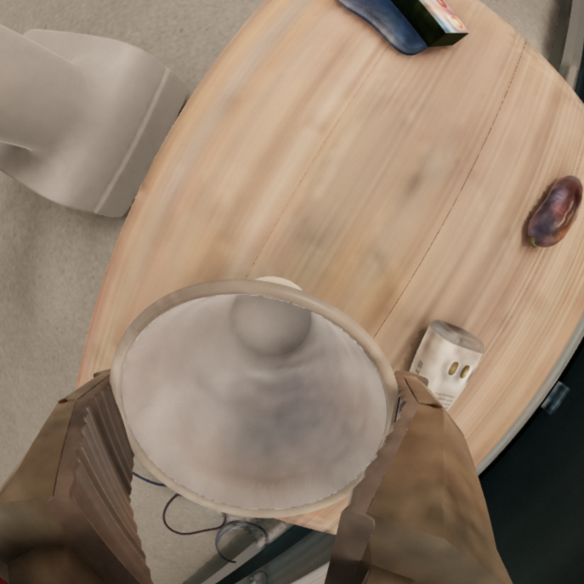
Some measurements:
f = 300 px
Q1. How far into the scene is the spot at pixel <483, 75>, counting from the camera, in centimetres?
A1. 24.2

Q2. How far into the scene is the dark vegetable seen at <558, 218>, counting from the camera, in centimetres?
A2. 24.2

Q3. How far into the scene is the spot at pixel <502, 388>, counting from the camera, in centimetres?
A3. 33.4

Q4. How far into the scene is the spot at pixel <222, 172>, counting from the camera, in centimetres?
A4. 27.6

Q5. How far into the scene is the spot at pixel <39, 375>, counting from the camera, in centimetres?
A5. 83.8

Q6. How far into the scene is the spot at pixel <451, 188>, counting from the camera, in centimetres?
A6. 27.7

